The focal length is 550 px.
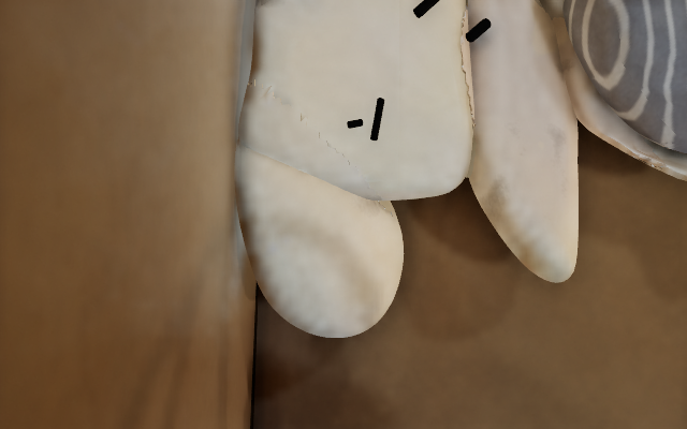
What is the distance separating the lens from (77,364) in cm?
7.9

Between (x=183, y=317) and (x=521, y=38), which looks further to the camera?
(x=521, y=38)

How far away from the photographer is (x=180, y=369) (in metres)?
0.135

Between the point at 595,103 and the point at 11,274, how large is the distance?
0.741 feet

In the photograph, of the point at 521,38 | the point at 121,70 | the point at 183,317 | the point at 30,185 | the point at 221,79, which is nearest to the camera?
the point at 30,185

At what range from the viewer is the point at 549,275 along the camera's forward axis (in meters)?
0.217

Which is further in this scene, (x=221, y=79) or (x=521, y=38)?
(x=521, y=38)

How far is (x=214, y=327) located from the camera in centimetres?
17.4

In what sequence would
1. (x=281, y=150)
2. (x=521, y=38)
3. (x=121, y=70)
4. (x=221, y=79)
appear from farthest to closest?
(x=521, y=38) > (x=281, y=150) > (x=221, y=79) > (x=121, y=70)

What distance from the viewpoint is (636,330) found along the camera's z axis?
0.247 m

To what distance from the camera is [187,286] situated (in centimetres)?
13.9

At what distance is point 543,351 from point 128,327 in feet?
0.662

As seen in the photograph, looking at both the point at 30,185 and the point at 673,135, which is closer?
the point at 30,185

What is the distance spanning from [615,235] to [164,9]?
221 millimetres

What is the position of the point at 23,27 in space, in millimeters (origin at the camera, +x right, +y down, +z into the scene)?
(-37, -21, 63)

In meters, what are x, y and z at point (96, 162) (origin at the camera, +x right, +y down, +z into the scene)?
(-0.037, -0.008, 0.083)

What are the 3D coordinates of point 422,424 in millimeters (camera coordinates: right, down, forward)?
(36, 95, 251)

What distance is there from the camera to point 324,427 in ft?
0.849

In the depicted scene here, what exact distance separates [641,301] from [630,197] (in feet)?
0.158

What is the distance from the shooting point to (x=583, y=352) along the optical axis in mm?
247

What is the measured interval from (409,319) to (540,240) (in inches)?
3.02

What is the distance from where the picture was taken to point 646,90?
21.5cm

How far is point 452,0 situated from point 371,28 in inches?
1.73
